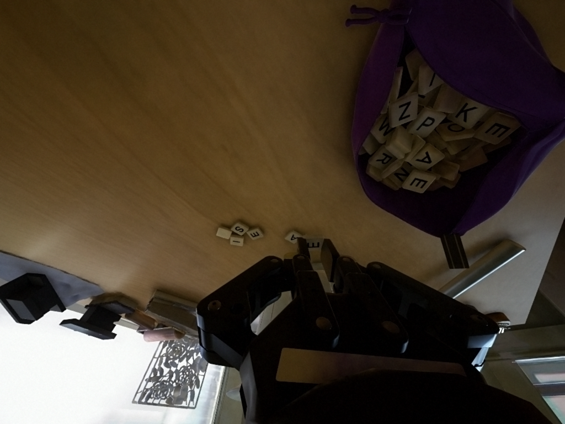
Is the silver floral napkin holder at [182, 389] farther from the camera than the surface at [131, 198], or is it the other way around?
silver floral napkin holder at [182, 389]
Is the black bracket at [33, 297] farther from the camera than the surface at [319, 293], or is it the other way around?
black bracket at [33, 297]
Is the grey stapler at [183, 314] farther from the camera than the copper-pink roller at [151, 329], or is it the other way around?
copper-pink roller
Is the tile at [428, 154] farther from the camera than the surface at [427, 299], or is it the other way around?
tile at [428, 154]
